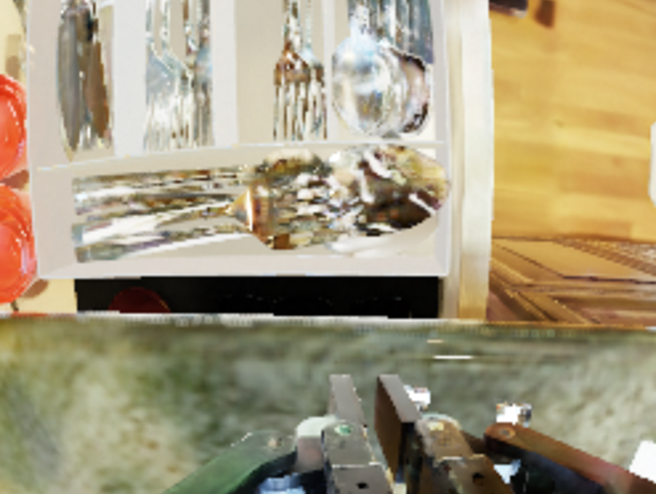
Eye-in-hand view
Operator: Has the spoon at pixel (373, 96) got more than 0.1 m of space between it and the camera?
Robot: Yes
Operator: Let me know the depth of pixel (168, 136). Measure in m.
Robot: Approx. 0.331 m
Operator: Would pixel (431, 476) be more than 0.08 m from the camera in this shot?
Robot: Yes
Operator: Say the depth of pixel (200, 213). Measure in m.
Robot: Approx. 0.310 m
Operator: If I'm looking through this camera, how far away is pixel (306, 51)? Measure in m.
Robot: Approx. 0.318 m
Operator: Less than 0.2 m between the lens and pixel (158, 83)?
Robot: No
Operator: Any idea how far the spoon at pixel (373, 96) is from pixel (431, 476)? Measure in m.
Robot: Approx. 0.242 m
